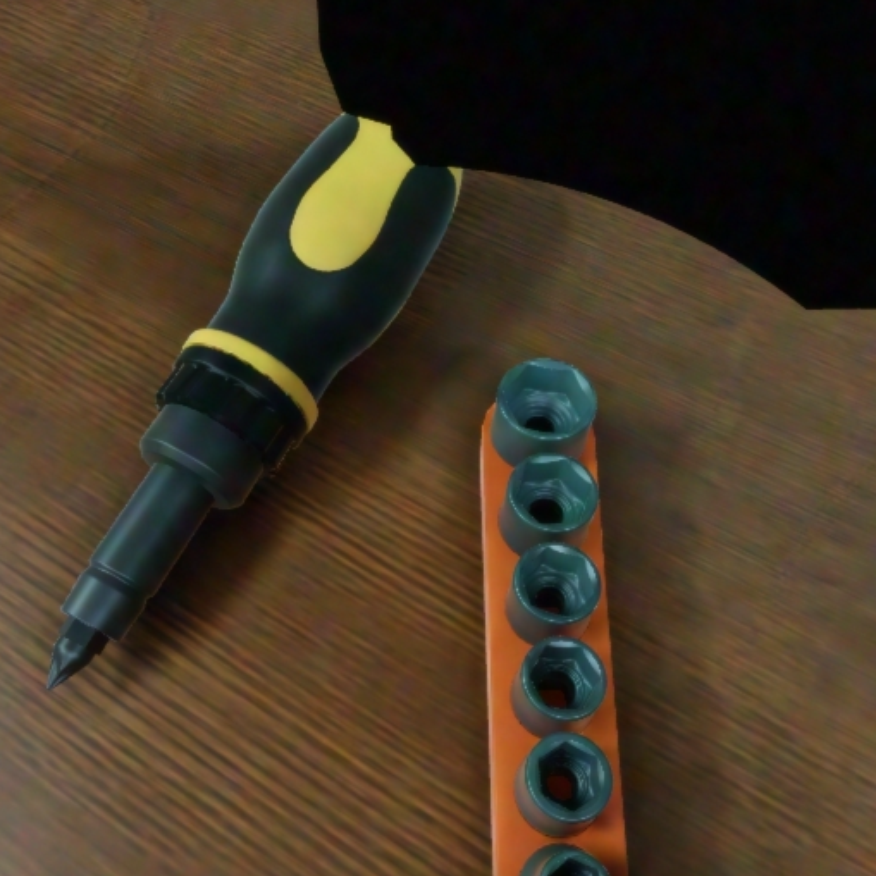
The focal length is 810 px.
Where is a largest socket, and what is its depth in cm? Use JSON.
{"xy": [524, 419], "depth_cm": 13.5}
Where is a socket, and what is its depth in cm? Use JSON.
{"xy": [582, 871], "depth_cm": 9.8}
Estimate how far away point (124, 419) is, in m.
0.149
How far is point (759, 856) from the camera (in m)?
0.114
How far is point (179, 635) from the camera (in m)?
0.129
